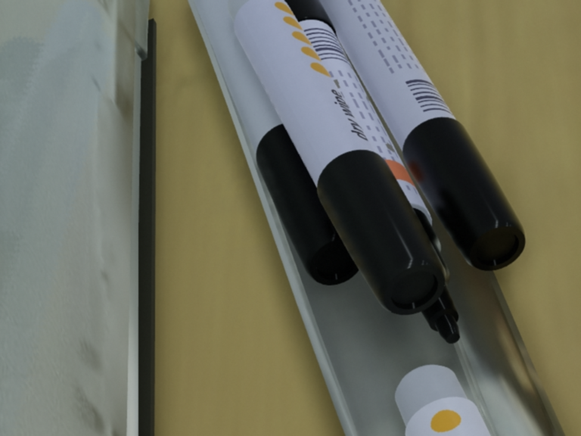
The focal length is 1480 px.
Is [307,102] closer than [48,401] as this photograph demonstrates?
No

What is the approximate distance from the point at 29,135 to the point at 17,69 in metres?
0.017

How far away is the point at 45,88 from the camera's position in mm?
357

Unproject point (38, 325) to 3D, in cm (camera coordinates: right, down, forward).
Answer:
(-5.3, 2.2, 30.9)

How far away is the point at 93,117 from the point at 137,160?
0.031 meters

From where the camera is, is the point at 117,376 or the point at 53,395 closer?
the point at 53,395

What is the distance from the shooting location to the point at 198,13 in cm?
43.9

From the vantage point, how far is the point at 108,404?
33.1cm

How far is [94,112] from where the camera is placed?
0.385 metres

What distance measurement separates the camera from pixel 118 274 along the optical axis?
0.364 meters

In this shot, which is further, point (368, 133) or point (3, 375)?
point (368, 133)

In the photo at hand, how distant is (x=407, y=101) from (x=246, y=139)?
0.047 metres

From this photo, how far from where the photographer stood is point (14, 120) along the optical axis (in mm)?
332

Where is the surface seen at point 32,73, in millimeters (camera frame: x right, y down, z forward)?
(-62, -35, 352)

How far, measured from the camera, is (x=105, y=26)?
418mm

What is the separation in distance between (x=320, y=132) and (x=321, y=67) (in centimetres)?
2.9

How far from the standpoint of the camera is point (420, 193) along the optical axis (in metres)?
0.379
